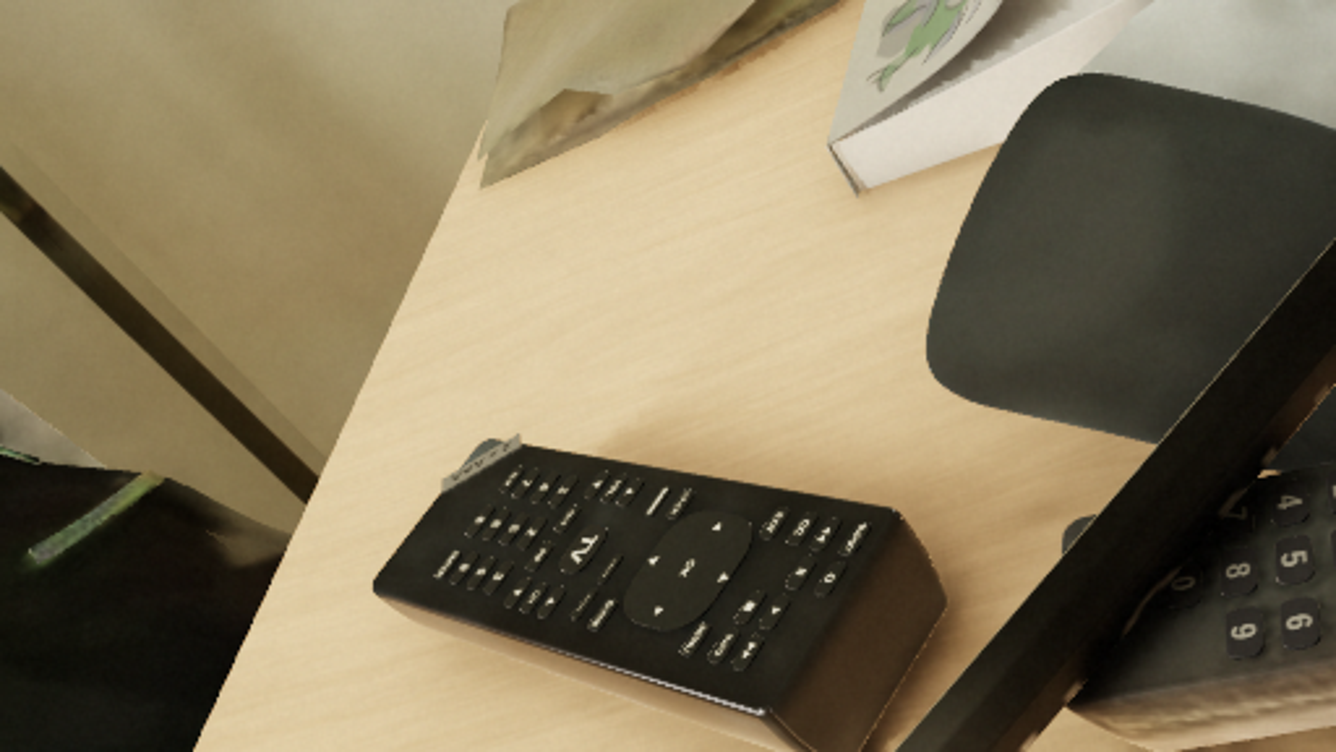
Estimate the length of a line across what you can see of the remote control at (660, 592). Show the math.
True size ≈ 5.5 cm
Edge pixels: (625, 699), (699, 475)
Size in the image = √((699 − 625)² + (699 − 475)²) = 236 px
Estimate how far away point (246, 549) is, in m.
0.869
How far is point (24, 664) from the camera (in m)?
0.817
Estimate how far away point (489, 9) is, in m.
1.243
